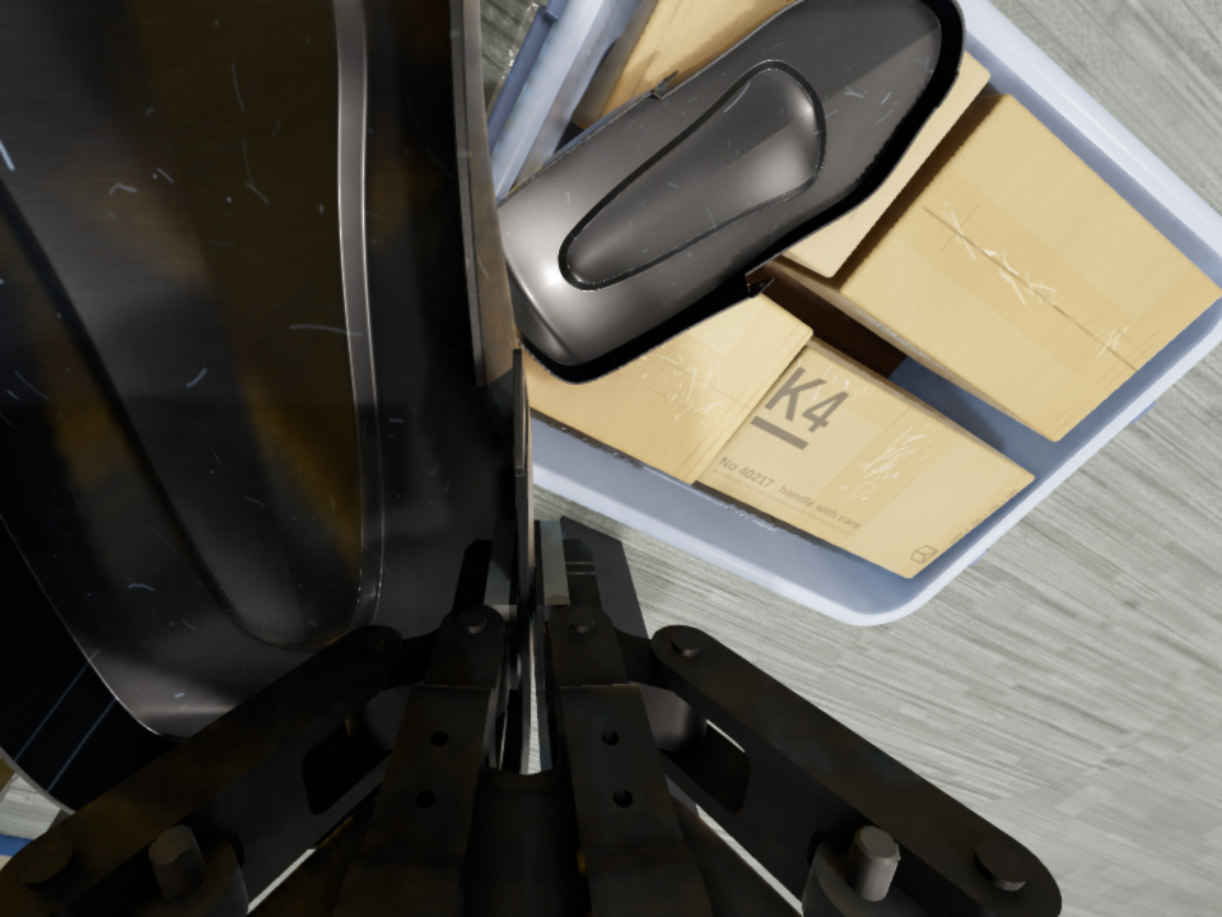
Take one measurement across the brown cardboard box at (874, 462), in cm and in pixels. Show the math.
True size ≈ 16.0 cm
Edges: (828, 541), (914, 396)
Size in pixels = √((914 − 828)² + (541 − 396)²) = 169 px
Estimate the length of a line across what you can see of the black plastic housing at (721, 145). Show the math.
True size ≈ 13.5 cm
Edges: (675, 71), (787, 250)
Size in pixels = √((787 − 675)² + (250 − 71)²) = 211 px
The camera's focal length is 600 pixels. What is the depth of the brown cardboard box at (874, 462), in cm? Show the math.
Depth = focal length × true size / size in pixels = 600 × 16.0 / 169 = 56.8 cm
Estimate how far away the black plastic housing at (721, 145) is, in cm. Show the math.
Depth = focal length × true size / size in pixels = 600 × 13.5 / 211 = 38.4 cm
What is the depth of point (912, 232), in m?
0.430
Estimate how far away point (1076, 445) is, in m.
0.545
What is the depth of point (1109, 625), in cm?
141.7
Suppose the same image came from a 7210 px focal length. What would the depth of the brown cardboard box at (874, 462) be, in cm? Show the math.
Depth = focal length × true size / size in pixels = 7210 × 16.0 / 169 = 682.6 cm
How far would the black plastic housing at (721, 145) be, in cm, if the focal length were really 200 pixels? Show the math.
Depth = focal length × true size / size in pixels = 200 × 13.5 / 211 = 12.8 cm
